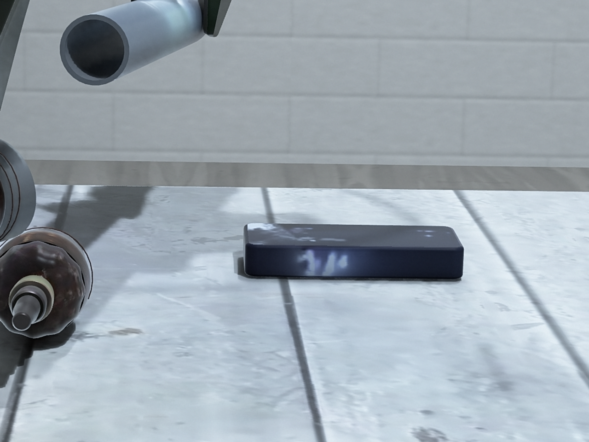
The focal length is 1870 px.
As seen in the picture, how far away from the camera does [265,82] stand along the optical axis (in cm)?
247.7

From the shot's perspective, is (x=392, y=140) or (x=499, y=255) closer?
(x=499, y=255)

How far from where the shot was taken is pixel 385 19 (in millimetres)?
2468

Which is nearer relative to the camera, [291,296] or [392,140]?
[291,296]

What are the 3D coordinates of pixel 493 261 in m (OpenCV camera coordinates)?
(0.082, 0.017, 0.772)

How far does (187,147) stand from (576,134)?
524 millimetres

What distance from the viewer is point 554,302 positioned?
71.1 centimetres

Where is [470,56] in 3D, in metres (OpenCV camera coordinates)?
(0.234, -0.218, 2.485)

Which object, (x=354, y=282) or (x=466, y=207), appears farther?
(x=466, y=207)

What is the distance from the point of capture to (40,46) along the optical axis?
2449 mm

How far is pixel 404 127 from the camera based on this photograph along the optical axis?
2.502 m

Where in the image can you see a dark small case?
(259, 240)

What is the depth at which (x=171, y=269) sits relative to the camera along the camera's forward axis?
74.6 cm

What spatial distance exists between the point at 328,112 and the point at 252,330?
1.837 m

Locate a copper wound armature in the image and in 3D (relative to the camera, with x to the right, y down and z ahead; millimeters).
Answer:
(59, 282), at (-79, 21, 625)

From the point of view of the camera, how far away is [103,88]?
2466 millimetres

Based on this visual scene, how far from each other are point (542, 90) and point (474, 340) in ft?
6.150

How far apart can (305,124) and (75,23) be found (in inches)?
73.69

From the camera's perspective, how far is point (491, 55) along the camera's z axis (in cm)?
248.7
